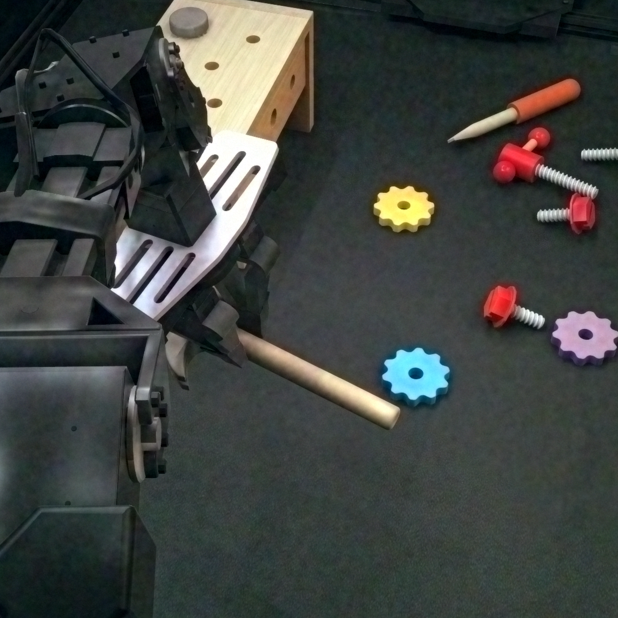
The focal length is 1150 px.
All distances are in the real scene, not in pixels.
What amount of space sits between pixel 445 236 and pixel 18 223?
0.66m

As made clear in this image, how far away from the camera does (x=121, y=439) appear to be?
11.47 inches

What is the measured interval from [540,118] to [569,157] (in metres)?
0.06

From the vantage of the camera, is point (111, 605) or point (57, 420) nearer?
point (111, 605)

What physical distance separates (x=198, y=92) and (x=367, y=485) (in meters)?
0.34

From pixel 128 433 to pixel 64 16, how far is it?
103.1 centimetres

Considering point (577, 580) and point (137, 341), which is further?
point (577, 580)

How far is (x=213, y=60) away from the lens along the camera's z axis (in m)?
0.97

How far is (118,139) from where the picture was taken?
0.46 meters

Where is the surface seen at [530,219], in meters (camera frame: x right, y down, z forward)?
(0.197, -0.080, 1.026)

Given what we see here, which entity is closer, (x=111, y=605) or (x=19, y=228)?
(x=111, y=605)

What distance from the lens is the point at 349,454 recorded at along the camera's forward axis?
0.85 m

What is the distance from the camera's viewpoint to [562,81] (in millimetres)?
1130

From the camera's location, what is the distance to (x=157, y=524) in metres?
0.81

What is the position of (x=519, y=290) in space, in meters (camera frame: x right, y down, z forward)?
(0.176, -0.015, 0.966)

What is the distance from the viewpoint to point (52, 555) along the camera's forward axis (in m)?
0.27

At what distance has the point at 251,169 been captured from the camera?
0.67 m
